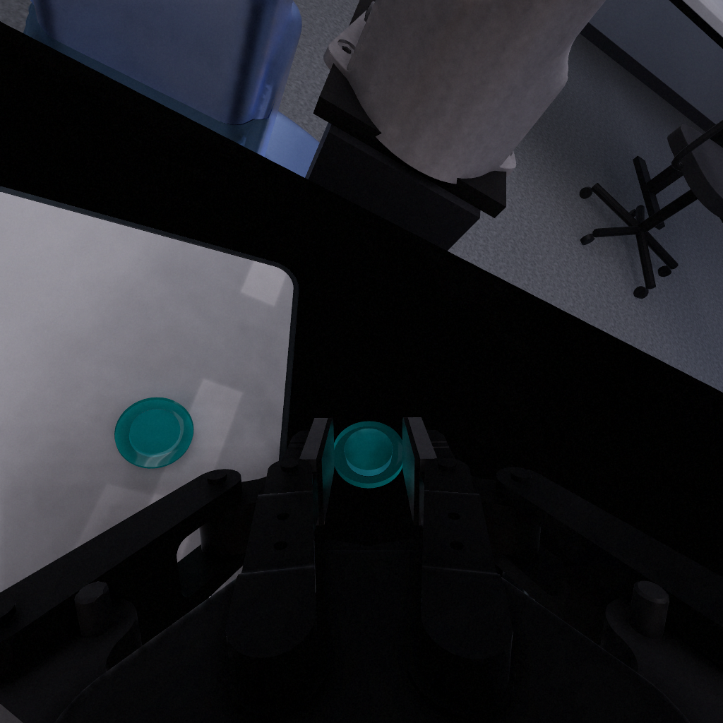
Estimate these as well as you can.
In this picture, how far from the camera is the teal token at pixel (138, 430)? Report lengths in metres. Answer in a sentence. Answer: The teal token at pixel (138, 430) appears at a camera distance of 0.162 metres.
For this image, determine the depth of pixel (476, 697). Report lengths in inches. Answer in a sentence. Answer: The camera sees pixel (476, 697) at a depth of 2.0 inches.
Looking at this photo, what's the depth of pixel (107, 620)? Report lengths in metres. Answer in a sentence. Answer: Seen from the camera, pixel (107, 620) lies at a depth of 0.072 metres.
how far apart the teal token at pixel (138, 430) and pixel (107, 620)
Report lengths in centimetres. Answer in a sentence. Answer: The estimated distance from pixel (107, 620) to the teal token at pixel (138, 430) is 10.1 centimetres.
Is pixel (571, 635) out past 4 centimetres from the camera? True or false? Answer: True
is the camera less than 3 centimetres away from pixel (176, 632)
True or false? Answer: False
